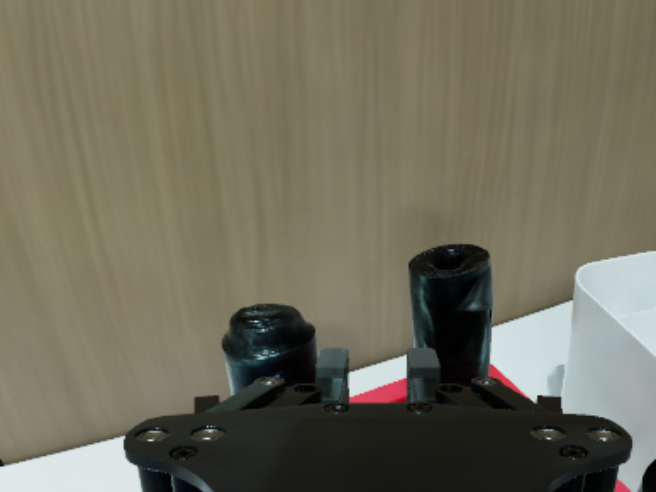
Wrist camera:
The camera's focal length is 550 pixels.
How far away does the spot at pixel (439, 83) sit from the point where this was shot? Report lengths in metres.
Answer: ~0.382 m
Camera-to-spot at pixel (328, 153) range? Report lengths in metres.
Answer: ~0.372 m
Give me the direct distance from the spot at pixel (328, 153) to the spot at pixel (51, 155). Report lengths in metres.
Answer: ~0.180 m
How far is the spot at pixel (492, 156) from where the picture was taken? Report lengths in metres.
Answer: ~0.427 m
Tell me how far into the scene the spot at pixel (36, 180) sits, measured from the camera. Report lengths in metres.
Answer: ~0.303 m
